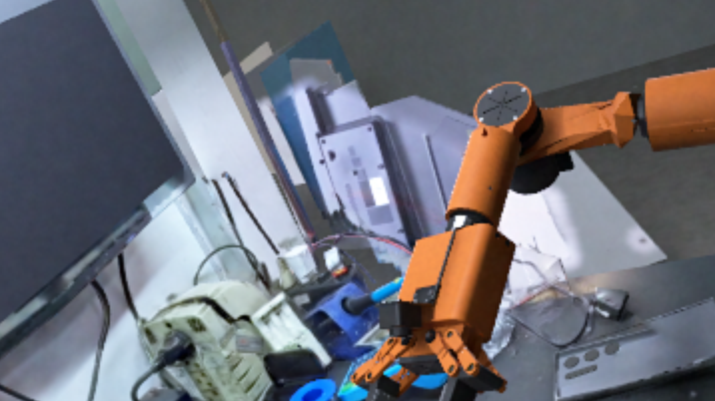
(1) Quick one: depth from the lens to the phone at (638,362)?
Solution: About 830 millimetres
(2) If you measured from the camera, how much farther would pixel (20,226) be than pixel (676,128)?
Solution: About 215 millimetres
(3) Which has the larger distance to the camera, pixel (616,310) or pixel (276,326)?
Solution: Pixel (276,326)
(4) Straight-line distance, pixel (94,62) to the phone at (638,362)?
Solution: About 712 millimetres
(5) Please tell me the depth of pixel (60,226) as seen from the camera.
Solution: About 927 millimetres
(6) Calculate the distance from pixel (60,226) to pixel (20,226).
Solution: About 52 millimetres
